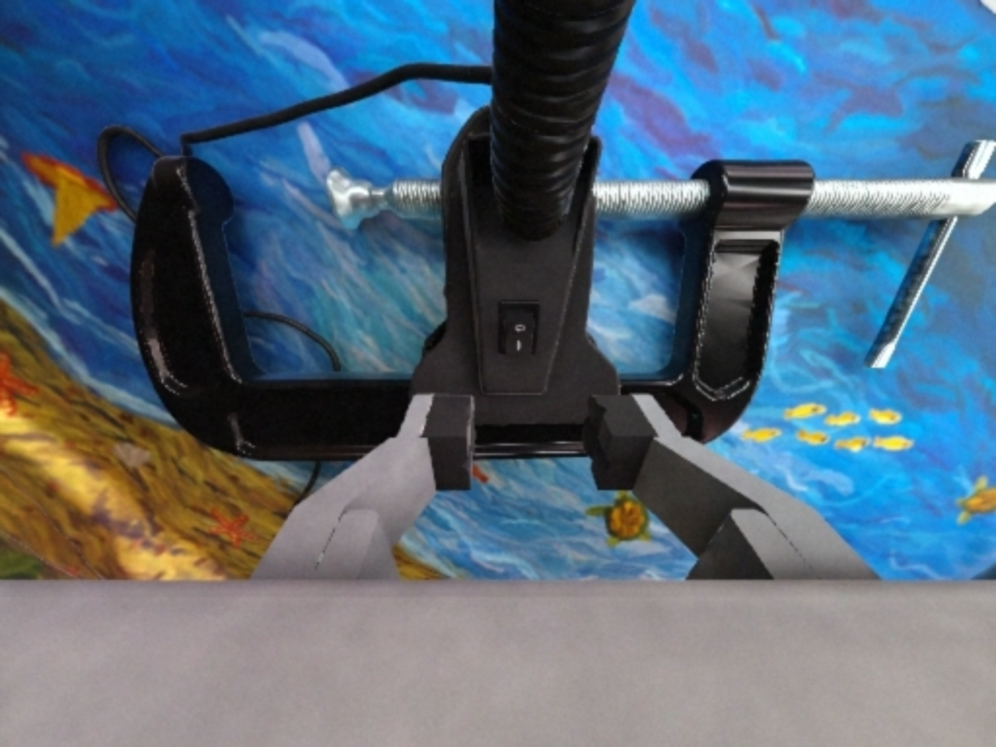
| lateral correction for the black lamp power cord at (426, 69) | left |
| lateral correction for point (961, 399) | right |
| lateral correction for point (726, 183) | right |
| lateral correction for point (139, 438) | left |
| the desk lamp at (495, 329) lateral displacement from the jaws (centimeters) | left by 1.0 |
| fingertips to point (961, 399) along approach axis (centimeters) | 8.2 |
